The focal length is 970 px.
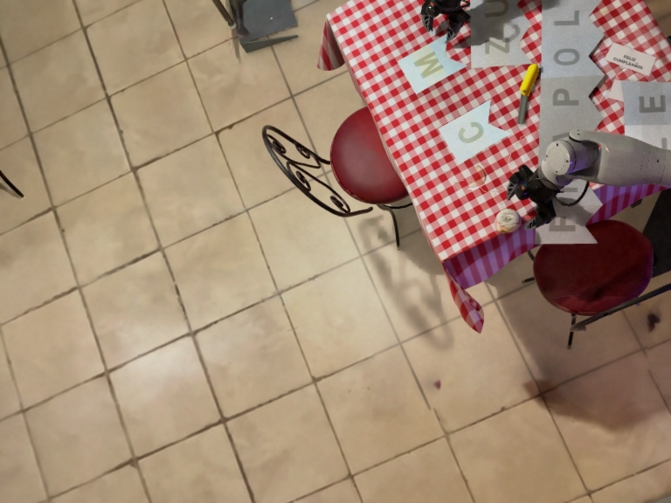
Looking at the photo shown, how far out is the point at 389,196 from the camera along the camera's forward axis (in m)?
2.824

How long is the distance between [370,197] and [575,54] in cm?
71.0

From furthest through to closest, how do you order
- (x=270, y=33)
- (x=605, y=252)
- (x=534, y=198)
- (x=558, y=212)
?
1. (x=270, y=33)
2. (x=605, y=252)
3. (x=558, y=212)
4. (x=534, y=198)

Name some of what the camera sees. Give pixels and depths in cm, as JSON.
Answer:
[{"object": "black iron chair", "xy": [367, 170], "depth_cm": 284.2}, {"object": "light blue pennant", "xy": [462, 137], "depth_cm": 252.6}, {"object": "grey long-handled dustpan", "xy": [263, 19], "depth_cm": 364.1}]

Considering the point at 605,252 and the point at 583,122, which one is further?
the point at 605,252

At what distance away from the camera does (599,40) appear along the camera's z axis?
250.7 centimetres

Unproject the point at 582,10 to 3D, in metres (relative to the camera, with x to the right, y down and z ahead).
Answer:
(0.649, -0.635, 2.542)

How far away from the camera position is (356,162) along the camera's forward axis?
2856 mm

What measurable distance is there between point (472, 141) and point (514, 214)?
9.58 inches

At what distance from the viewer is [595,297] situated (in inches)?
102.80

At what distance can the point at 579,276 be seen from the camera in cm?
263.2

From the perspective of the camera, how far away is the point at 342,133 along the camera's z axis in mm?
2892

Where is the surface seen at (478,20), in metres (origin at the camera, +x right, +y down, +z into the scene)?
(0.384, -0.621, 2.598)

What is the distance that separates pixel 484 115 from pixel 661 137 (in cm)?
44.6

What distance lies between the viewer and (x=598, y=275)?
2.621 meters

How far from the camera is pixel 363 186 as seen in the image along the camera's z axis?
283.8 centimetres

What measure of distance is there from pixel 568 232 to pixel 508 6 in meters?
0.641

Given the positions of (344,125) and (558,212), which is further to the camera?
(344,125)
